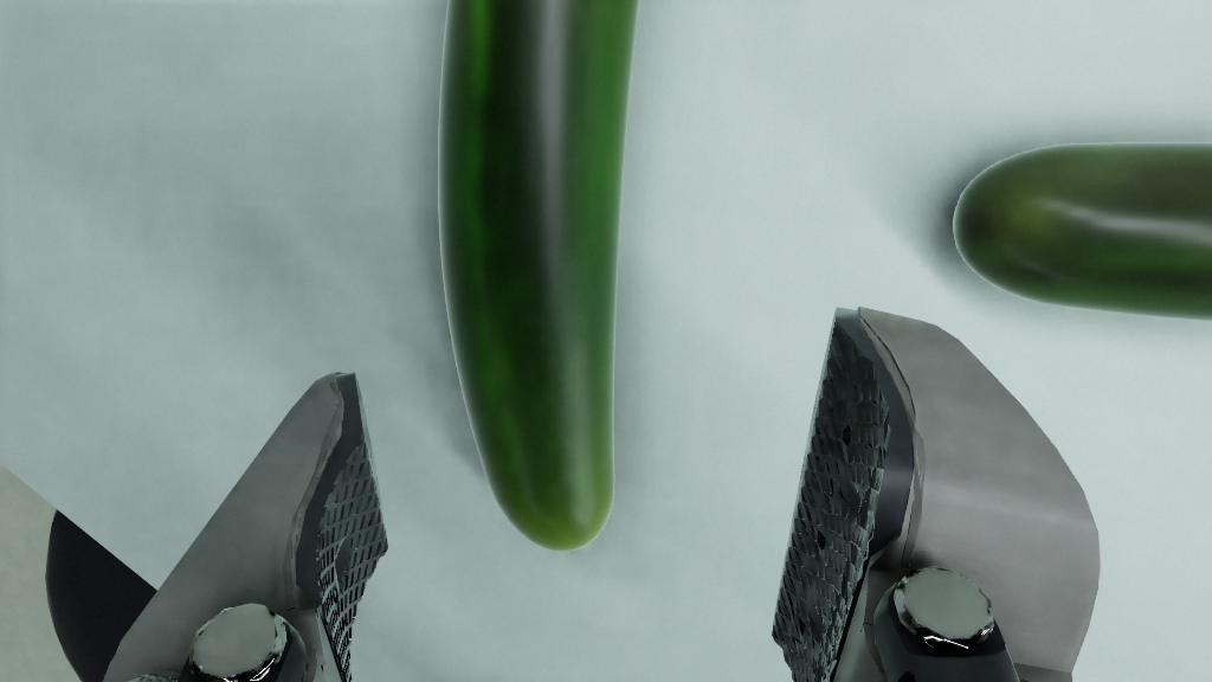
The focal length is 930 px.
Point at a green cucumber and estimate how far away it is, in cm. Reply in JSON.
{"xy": [554, 297], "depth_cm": 17.6}
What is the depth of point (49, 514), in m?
1.217
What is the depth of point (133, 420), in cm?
24.0
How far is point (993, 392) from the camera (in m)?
0.090
